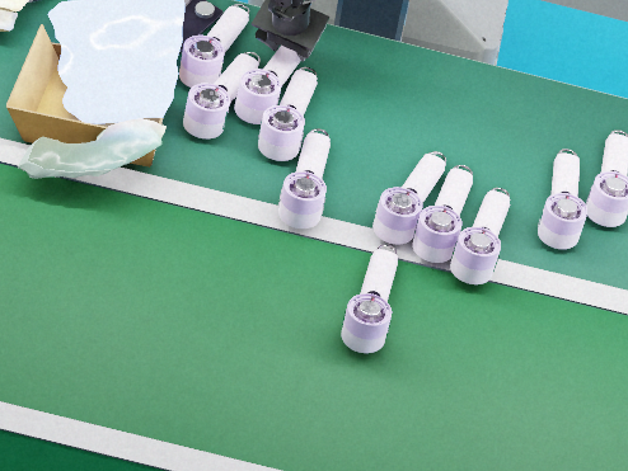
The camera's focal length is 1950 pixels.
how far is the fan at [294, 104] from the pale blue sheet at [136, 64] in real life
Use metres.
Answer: 0.25 m.
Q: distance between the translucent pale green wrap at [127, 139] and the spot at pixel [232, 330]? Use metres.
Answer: 0.33 m.
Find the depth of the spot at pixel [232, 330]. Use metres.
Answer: 2.77 m.
